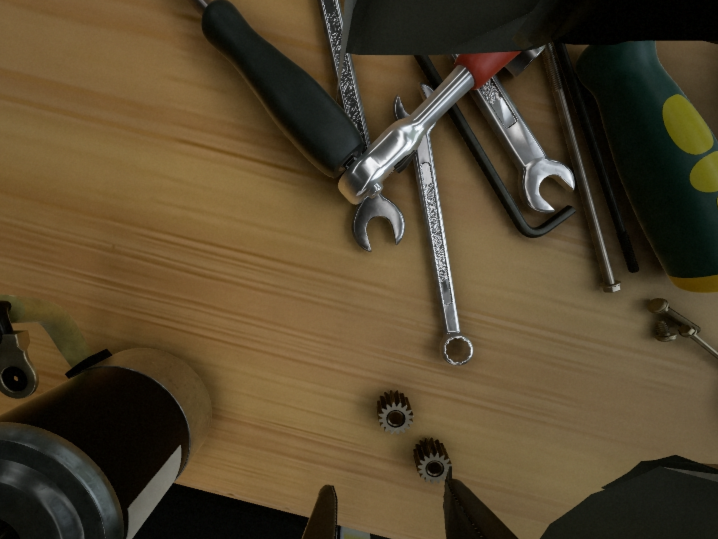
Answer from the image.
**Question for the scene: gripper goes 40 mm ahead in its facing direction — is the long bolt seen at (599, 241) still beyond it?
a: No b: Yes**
b

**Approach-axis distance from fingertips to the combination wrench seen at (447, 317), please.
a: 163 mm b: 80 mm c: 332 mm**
b

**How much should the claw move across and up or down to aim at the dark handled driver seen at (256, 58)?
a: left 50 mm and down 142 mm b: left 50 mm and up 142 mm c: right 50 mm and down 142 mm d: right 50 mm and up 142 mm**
b

